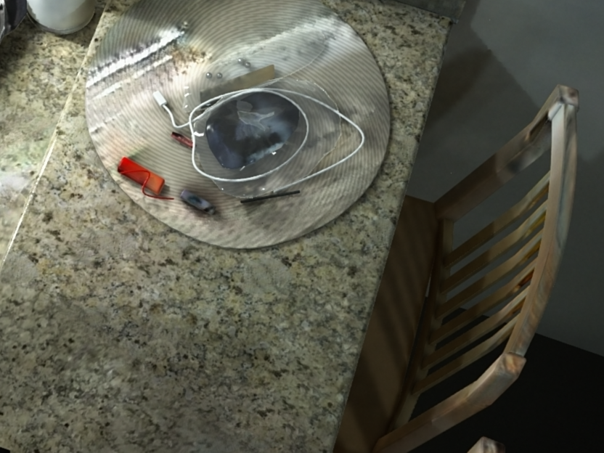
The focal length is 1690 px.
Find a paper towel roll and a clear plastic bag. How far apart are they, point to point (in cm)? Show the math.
Paper towel roll: pixel (54, 5), depth: about 253.5 cm
Clear plastic bag: pixel (258, 130), depth: about 238.9 cm
Difference across the image: about 36.2 cm
Depth difference = 253.5 - 238.9 = 14.6 cm
Straight-line distance = sqrt(difference across the image^2 + depth difference^2) = sqrt(36.2^2 + 14.6^2) = 39.0 cm
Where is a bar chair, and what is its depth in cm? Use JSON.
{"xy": [380, 382], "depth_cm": 262.8}
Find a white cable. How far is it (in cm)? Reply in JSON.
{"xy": [160, 97], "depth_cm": 241.7}
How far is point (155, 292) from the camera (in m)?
2.29
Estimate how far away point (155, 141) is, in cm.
239.8
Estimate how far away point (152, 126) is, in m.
2.41
